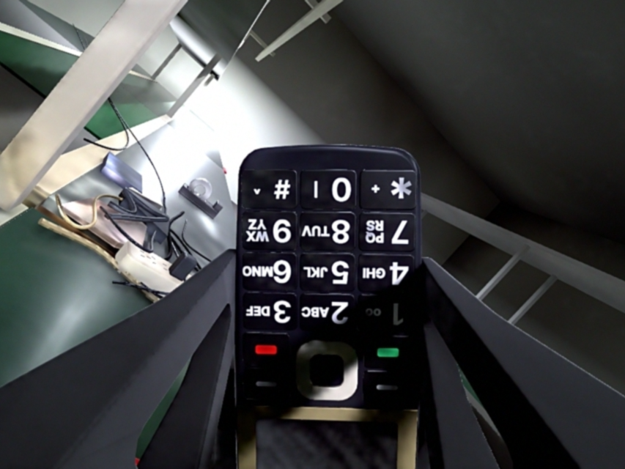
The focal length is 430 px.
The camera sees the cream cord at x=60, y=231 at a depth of 50.0 centimetres.
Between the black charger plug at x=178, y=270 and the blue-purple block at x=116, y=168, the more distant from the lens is the blue-purple block.
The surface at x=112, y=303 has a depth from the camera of 48.7 centimetres.
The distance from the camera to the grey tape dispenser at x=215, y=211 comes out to 120.4 centimetres.
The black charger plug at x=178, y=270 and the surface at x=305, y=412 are 50.8 centimetres apart.
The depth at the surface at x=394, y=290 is 10.6 centimetres.
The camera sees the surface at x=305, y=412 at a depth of 11.1 centimetres.
